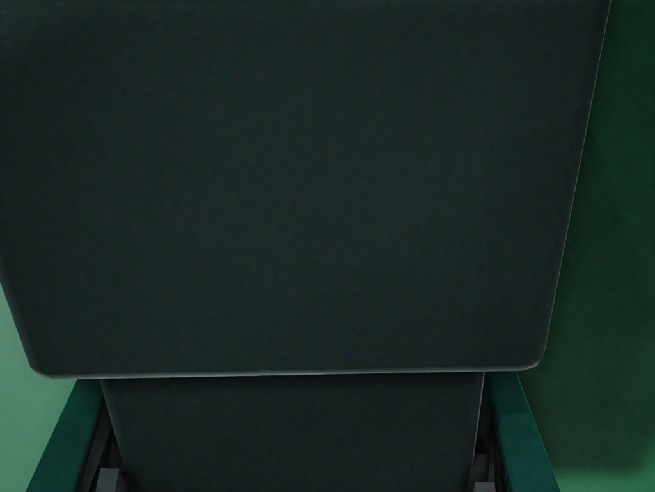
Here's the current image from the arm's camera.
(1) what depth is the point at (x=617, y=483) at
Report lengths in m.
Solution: The z-distance from the camera to the point at (x=617, y=483) is 0.131 meters.
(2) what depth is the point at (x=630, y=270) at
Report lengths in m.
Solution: The z-distance from the camera to the point at (x=630, y=270) is 0.104 meters.
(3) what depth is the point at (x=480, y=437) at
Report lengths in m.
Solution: The z-distance from the camera to the point at (x=480, y=437) is 0.083 meters.
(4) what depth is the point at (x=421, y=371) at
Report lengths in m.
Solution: The z-distance from the camera to the point at (x=421, y=371) is 0.066 meters.
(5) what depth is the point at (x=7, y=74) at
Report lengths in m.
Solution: The z-distance from the camera to the point at (x=7, y=74) is 0.050 meters.
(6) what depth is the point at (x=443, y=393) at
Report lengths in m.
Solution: The z-distance from the camera to the point at (x=443, y=393) is 0.073 meters.
